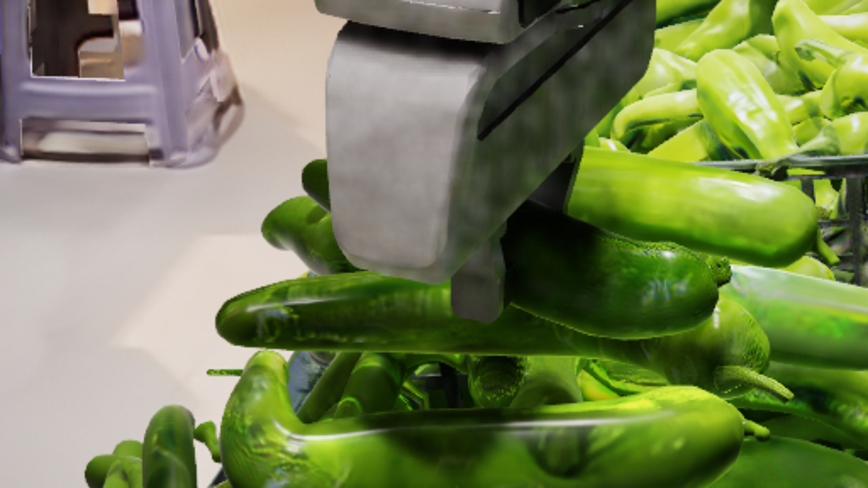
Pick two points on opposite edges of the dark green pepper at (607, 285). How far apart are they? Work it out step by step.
True size ≈ 3.6 cm
Edge pixels: (593, 335), (622, 235)
Apparent size = √((622 − 593)² + (335 − 235)²) = 104 px
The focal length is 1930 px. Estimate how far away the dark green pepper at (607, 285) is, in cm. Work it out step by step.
Distance = focal length × true size ÷ apparent size = 1930 × 3.6 ÷ 104 = 66.8 cm
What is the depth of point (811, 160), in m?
0.91
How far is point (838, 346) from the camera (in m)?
0.74
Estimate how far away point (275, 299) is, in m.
0.75
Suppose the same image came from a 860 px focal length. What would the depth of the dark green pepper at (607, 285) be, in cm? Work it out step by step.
Distance = focal length × true size ÷ apparent size = 860 × 3.6 ÷ 104 = 29.8 cm
